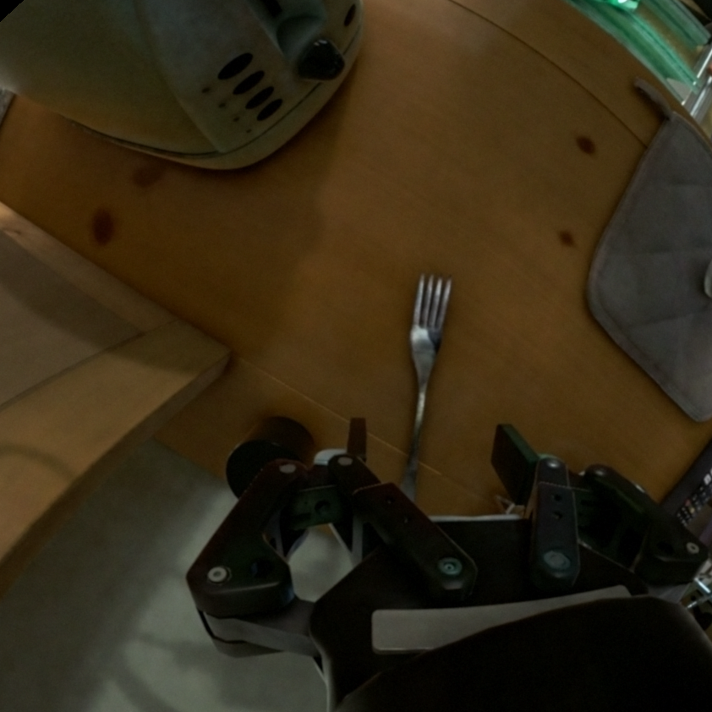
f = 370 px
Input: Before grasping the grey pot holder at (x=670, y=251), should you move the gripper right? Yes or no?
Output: yes
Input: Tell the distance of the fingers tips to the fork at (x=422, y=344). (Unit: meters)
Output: 0.087 meters
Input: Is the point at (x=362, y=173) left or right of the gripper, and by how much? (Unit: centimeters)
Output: left 3.2 centimeters
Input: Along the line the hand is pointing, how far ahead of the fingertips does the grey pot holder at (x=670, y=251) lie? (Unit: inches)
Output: 3.0 inches
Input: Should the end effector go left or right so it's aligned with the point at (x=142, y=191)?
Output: left
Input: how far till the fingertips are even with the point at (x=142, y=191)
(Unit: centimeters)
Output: 8.9 centimeters
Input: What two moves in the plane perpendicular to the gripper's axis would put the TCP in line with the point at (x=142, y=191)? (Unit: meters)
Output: left 0.192 meters; up 0.148 meters
